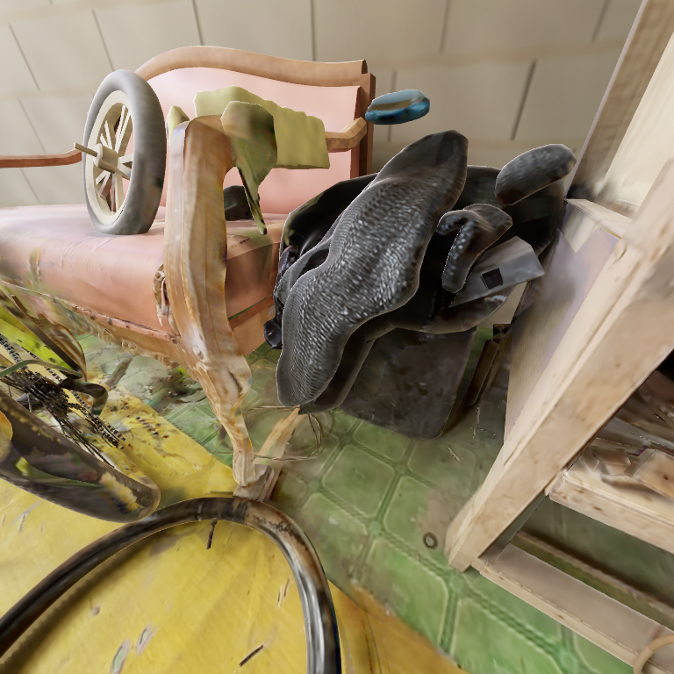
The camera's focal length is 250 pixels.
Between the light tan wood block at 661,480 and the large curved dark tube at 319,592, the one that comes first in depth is the light tan wood block.
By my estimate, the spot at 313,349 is 28.2 centimetres from the camera.
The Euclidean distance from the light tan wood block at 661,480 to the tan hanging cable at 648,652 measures 27.8 centimetres.
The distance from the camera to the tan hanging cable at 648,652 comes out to 29.8 centimetres.
